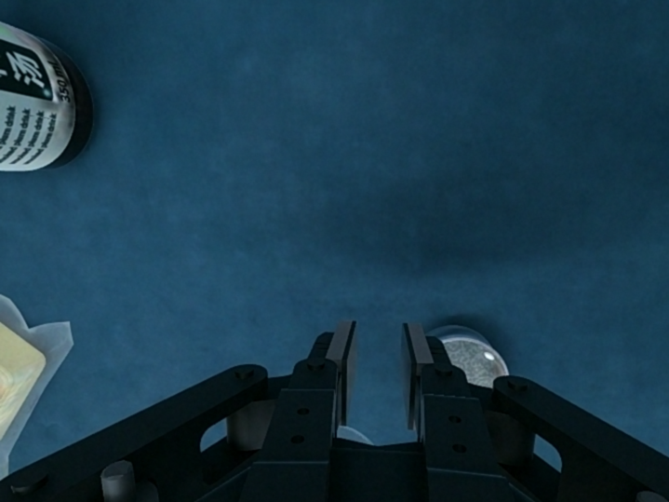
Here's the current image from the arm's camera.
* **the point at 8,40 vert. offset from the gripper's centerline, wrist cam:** up 118 mm
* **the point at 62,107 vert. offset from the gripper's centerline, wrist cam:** up 95 mm
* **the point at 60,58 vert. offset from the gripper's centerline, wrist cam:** up 118 mm
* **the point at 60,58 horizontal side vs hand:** left
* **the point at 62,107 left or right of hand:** left
